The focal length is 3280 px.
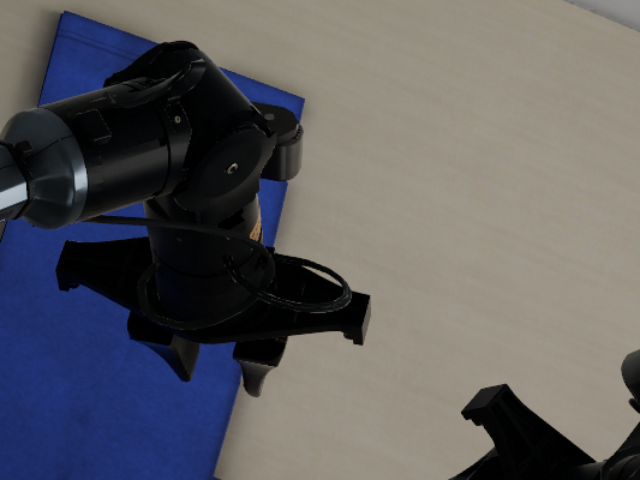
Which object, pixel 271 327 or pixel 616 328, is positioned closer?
pixel 271 327

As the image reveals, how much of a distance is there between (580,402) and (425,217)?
0.476ft

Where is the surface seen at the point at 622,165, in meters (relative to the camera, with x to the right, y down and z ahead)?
(0.189, -0.047, 2.047)

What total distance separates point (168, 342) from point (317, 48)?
34.8 centimetres

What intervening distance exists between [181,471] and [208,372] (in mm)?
70

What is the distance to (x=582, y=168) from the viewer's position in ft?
6.675

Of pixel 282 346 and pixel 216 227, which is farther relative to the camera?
pixel 282 346

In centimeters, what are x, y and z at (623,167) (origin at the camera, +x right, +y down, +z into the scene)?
(19.0, -4.5, 204.7)

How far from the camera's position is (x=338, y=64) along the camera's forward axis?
2006 mm

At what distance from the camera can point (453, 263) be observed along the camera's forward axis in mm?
1966

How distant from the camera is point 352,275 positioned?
1.936 metres

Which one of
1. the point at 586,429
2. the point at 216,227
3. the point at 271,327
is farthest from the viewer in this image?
the point at 586,429

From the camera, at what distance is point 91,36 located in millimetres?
1939

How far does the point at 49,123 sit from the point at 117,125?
0.110 ft

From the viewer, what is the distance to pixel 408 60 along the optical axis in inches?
79.77

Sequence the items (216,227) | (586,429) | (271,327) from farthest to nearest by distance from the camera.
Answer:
(586,429), (271,327), (216,227)

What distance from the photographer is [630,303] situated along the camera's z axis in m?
1.999

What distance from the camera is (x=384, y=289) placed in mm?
1939

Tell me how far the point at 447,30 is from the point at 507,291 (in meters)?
0.182

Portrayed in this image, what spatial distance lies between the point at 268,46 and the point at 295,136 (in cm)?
29.8

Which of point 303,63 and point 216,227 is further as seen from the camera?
point 303,63

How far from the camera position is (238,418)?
6.109ft

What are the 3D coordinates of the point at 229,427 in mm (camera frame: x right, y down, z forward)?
(-51, 106, 1857)
